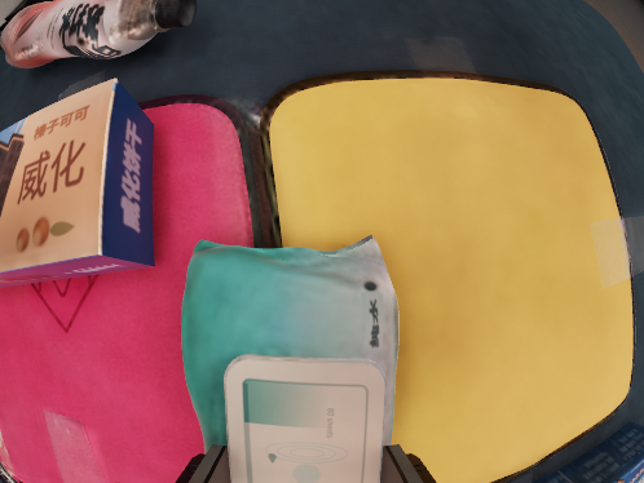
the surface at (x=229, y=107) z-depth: 17.4 cm
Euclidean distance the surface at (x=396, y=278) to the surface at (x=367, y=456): 9.1 cm
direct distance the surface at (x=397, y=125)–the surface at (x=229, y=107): 10.4 cm
